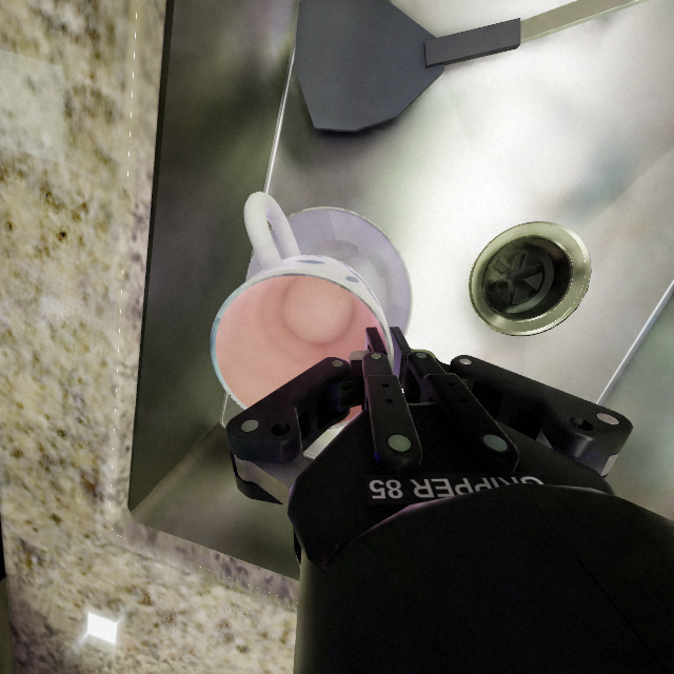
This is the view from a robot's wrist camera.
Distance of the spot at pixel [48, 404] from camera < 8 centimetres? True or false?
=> false
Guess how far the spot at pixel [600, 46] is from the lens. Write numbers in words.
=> twenty-one centimetres
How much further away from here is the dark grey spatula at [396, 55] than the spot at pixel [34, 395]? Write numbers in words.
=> five centimetres
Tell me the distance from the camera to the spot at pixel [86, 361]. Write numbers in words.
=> sixteen centimetres
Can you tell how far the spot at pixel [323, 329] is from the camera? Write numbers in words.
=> twenty-three centimetres
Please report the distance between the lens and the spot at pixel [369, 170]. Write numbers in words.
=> twenty-six centimetres
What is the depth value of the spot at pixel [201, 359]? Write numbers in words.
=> twenty-five centimetres
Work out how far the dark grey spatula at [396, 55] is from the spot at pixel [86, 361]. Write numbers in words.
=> thirty-one centimetres
